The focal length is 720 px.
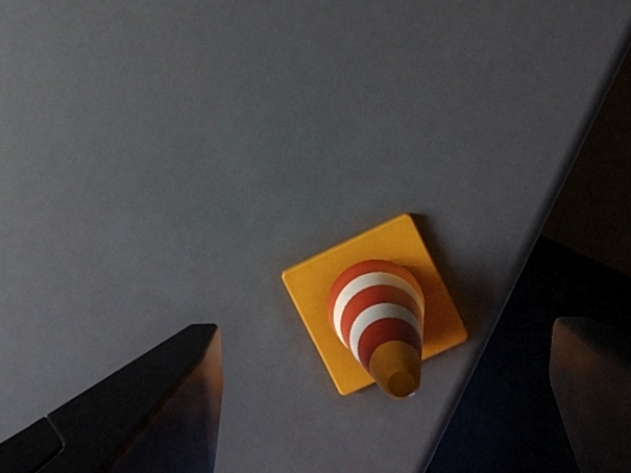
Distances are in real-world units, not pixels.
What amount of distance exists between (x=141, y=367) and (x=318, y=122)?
0.070m

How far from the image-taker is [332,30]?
13.6 cm

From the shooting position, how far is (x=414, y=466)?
0.494ft

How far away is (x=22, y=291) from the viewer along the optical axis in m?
0.144

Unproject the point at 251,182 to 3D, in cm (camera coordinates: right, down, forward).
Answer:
(-1.2, -1.1, 14.1)

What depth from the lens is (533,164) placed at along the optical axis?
0.141 meters

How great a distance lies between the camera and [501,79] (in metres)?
0.138

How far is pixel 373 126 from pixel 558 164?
0.036m

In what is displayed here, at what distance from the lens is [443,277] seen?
0.473ft

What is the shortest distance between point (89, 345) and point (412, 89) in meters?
0.082

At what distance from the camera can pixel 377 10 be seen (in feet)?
0.445

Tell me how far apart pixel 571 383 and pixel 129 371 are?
5.7cm

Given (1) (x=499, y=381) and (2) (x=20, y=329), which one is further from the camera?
(1) (x=499, y=381)

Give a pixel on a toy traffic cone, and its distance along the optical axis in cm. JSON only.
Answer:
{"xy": [388, 292], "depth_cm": 12.5}

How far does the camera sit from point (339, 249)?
0.140 m

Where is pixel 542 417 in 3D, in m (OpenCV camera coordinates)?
(0.216, 0.172, 0.697)

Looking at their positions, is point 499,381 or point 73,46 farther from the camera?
point 499,381
